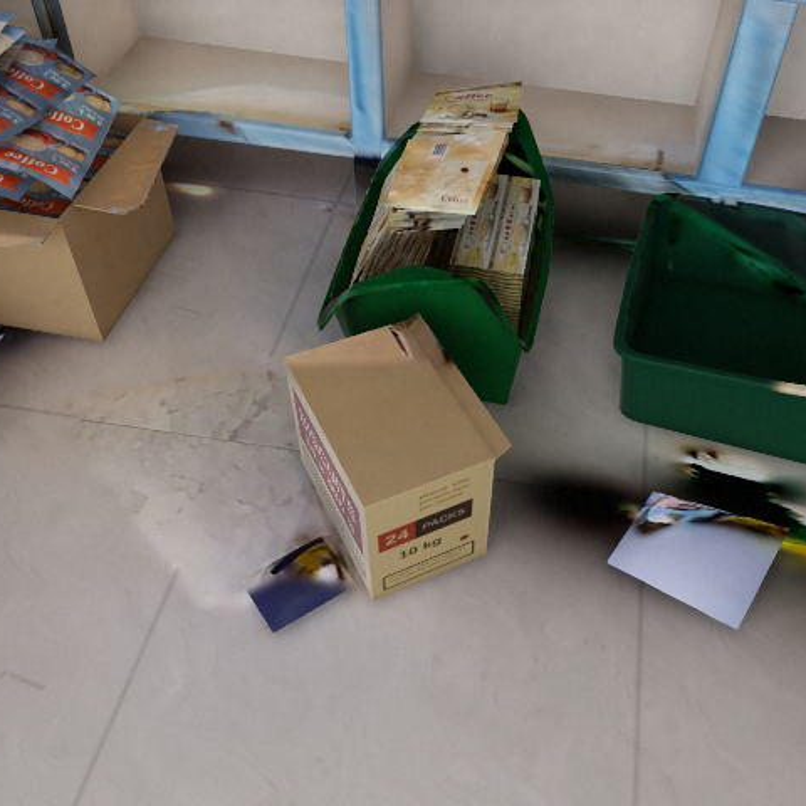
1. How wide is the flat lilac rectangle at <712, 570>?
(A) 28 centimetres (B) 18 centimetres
B
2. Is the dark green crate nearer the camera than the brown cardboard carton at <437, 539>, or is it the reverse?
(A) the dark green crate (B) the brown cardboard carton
B
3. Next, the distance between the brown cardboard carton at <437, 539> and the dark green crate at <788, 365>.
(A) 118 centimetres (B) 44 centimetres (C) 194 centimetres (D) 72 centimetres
D
